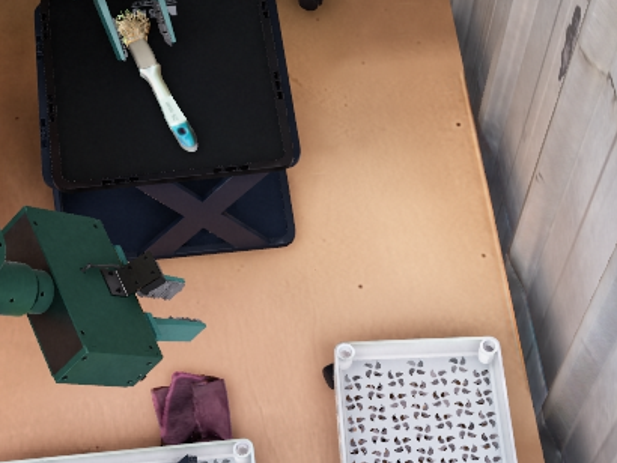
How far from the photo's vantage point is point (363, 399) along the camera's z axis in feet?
4.89

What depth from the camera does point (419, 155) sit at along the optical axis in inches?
67.97

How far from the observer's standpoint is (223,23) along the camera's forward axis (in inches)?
62.79

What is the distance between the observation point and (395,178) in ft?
5.60

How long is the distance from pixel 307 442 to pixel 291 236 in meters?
0.25

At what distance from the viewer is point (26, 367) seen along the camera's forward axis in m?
1.56

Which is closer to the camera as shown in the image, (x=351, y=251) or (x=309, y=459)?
(x=309, y=459)

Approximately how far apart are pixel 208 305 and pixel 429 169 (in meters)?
0.32

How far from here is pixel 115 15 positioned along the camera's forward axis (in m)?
1.59

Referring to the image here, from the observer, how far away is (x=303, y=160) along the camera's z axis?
1.72 metres

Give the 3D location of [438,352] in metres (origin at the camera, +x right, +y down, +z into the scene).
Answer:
(0.137, 0.127, 1.517)

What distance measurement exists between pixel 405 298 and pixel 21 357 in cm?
43.0

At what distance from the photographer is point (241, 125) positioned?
152.3 cm

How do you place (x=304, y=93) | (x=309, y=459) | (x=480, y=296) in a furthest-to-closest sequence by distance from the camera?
(x=304, y=93) → (x=480, y=296) → (x=309, y=459)

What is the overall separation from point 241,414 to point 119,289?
0.38m

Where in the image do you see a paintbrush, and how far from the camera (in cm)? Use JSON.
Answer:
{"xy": [176, 118], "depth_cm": 151.3}

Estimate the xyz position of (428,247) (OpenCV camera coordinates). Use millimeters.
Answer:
(138, 18, 1659)

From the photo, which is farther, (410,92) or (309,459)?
(410,92)
